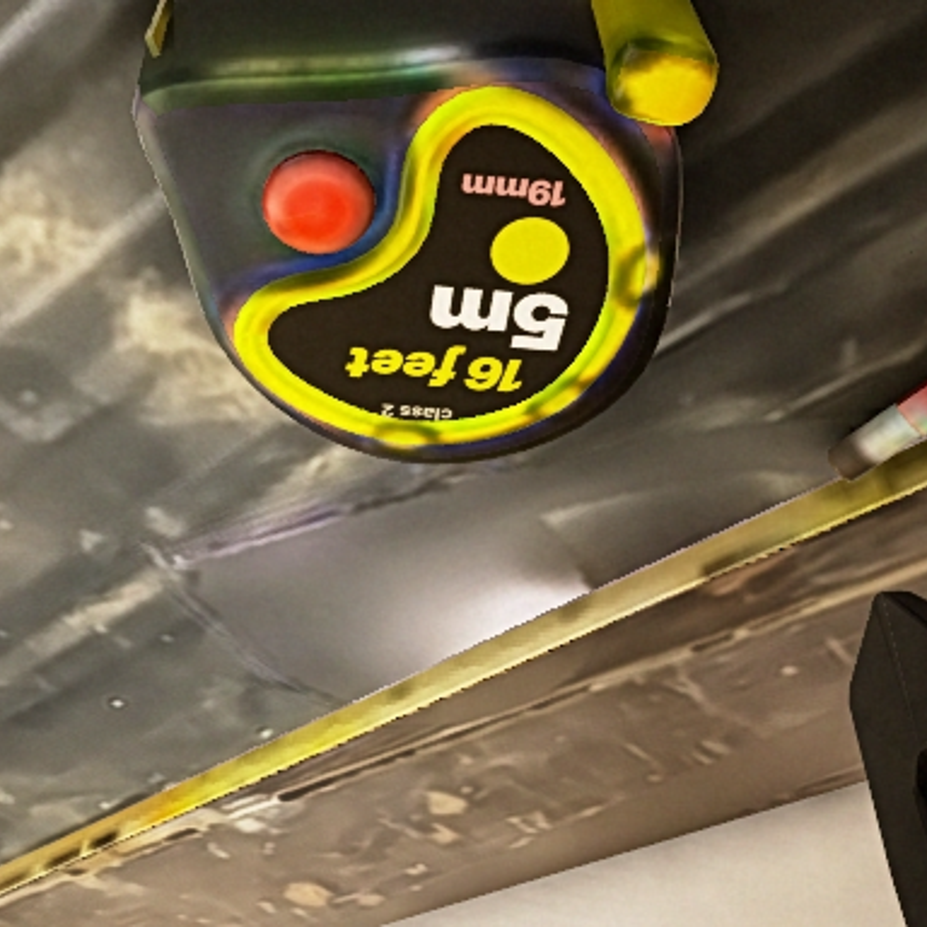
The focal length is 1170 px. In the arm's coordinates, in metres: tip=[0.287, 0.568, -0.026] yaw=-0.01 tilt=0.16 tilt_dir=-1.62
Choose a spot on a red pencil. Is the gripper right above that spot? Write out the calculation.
Red pencil: pixel (923, 399)
Spot straight below the gripper: (398, 274)
Offset right in the picture ≈ 0.094 m
Offset up in the picture ≈ -0.048 m
Picture right, in the arm's axes = (cos(yaw), sin(yaw)) = (cos(-0.01), sin(-0.01)) = (1.000, -0.010)
Picture up, in the arm's axes = (-sin(yaw), cos(yaw)) = (0.010, 1.000)
Move = offset right × picture right + offset up × picture up = 0.094 × (1.000, -0.010) + (-0.048) × (0.010, 1.000) = (0.094, -0.049) m
Goal = tip + move = (0.287, 0.568) + (0.094, -0.049) = (0.381, 0.519) m
Length of the move = √(0.094² + (-0.049)²) = 0.106 m
Lined up (within 0.02 m)? 0.106 ≥ 0.02, so no
